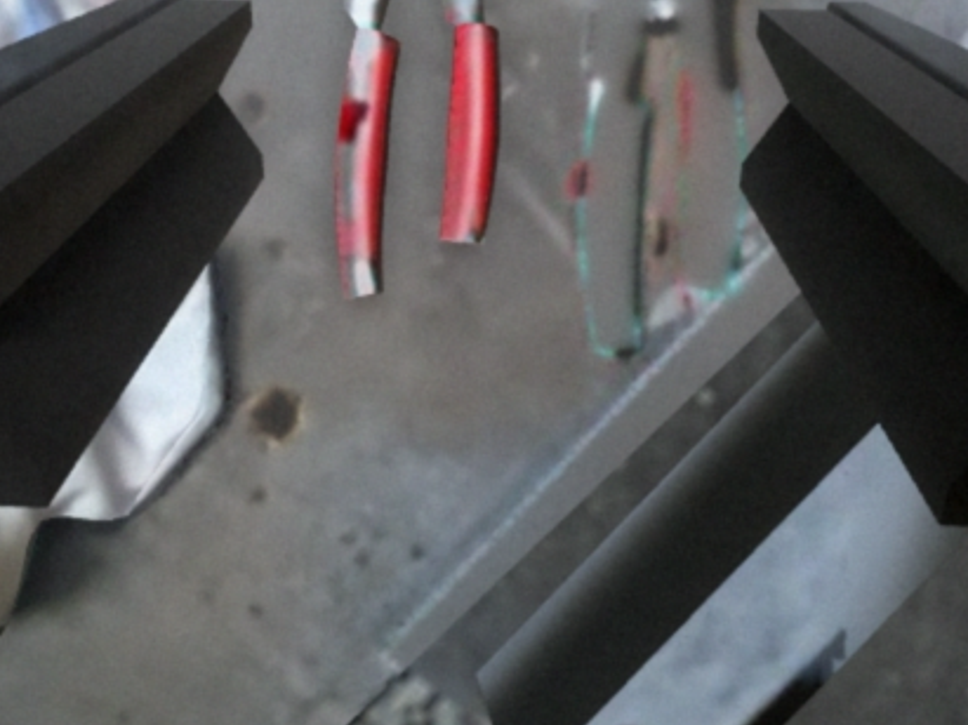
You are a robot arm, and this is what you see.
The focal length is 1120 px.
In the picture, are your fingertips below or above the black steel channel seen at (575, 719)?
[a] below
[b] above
b
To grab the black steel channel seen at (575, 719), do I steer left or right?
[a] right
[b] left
a
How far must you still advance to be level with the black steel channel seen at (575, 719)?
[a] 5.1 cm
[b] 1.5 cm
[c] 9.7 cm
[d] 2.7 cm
c
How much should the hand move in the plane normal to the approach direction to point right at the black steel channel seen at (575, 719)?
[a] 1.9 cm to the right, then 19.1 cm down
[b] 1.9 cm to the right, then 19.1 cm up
a
